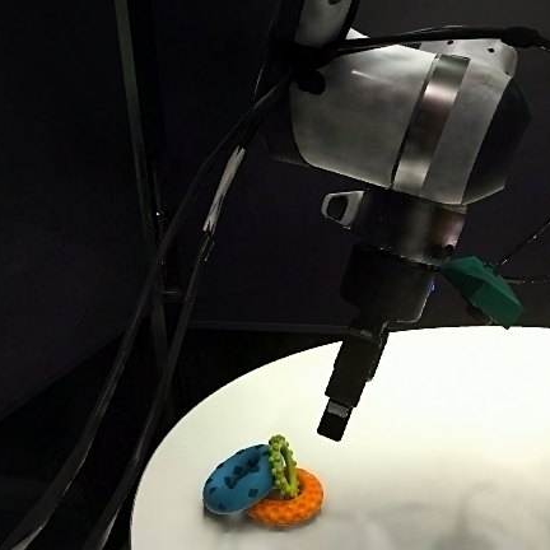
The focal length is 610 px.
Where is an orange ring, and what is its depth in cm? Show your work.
Location: (311, 489)
Edges: (265, 523), (318, 479)
Span in pixels = √((318 - 265)² + (523 - 479)²) = 69 px
Real span ≈ 7.5 cm
Depth = focal length · real span / span in pixels = 610 · 7.5 / 69 = 66.3 cm
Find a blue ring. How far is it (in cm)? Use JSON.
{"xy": [243, 479], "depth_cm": 62.0}
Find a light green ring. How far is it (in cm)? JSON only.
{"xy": [282, 446], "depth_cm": 65.4}
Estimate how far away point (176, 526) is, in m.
0.636
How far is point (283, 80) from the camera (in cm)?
37.1
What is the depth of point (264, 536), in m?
0.607
